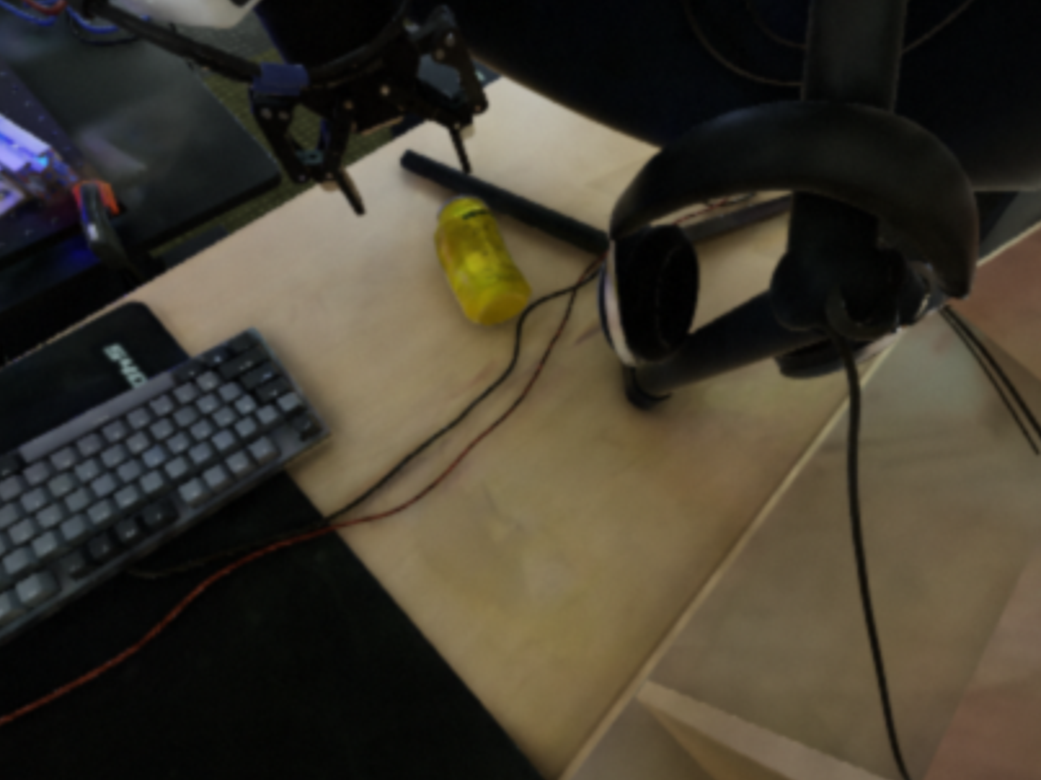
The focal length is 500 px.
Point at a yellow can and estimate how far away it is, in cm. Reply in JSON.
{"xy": [486, 256], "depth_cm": 47.5}
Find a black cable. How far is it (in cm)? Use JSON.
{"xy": [884, 701], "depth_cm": 33.4}
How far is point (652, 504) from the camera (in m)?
0.48
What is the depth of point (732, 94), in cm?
36.3
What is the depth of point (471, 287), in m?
0.47
